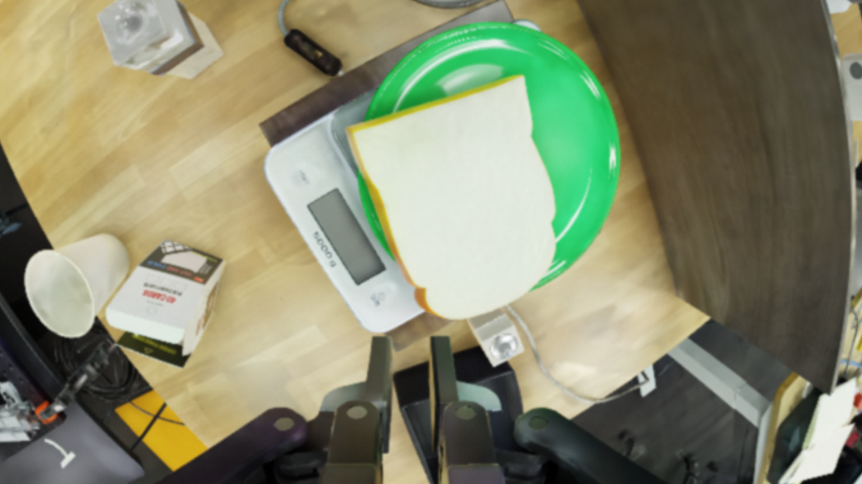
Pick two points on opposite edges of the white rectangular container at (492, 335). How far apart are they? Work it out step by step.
Real span ≈ 4.0 cm
Edges: (479, 343), (514, 324)
Span in the image = √((514 - 479)² + (343 - 324)²) = 40 px
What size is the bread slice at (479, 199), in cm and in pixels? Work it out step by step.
Real span ≈ 10.4 cm
Edges: (382, 230), (549, 178)
Span in the image = √((549 - 382)² + (230 - 178)²) = 175 px
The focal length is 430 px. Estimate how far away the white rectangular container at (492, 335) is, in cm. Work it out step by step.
Distance = focal length × real span / span in the image = 430 × 4.0 / 40 = 43.0 cm
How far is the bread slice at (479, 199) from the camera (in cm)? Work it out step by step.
Distance = focal length × real span / span in the image = 430 × 10.4 / 175 = 25.6 cm
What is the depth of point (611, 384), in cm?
56.0
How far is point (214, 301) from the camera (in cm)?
43.6
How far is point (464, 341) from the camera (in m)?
0.50
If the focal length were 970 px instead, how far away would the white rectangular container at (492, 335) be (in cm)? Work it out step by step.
Distance = focal length × real span / span in the image = 970 × 4.0 / 40 = 97.0 cm
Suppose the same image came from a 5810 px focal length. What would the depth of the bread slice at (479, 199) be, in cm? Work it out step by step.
Distance = focal length × real span / span in the image = 5810 × 10.4 / 175 = 345.3 cm
